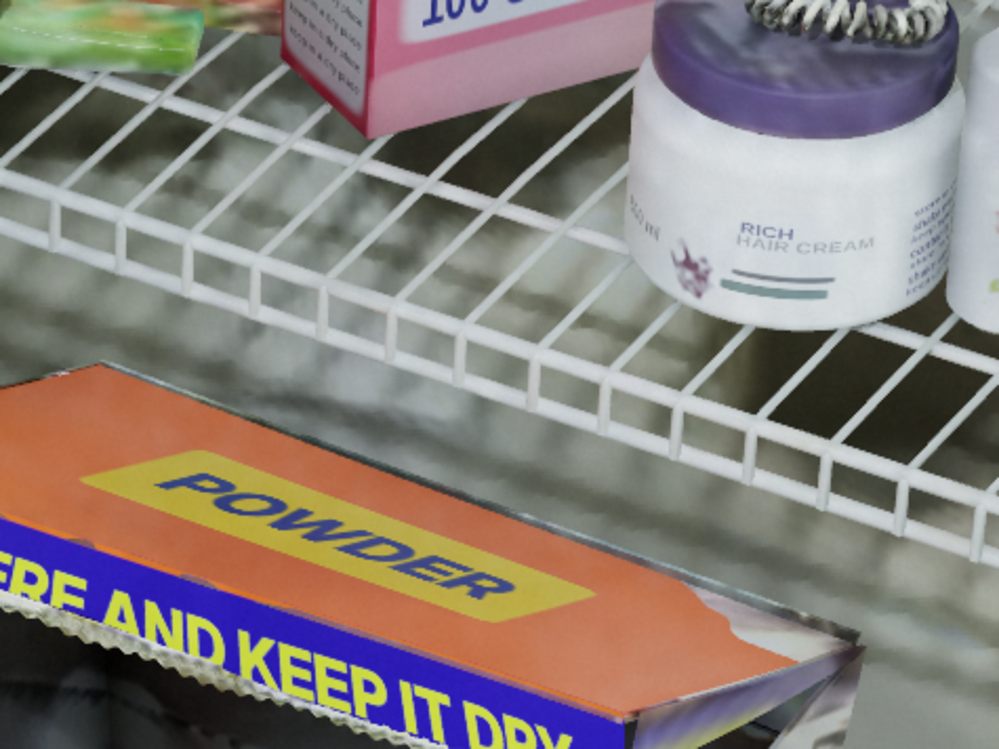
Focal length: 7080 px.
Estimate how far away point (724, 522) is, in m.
2.68
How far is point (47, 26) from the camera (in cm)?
237.2
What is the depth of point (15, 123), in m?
2.77
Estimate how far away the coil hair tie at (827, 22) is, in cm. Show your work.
Actual size ≈ 5.9 cm
Opposite edges: (755, 22), (943, 22)
Size in the image = 943 - 755 = 188 px
Depth = focal length * actual size / size in the image = 7080 * 5.9 / 188 = 222.2 cm
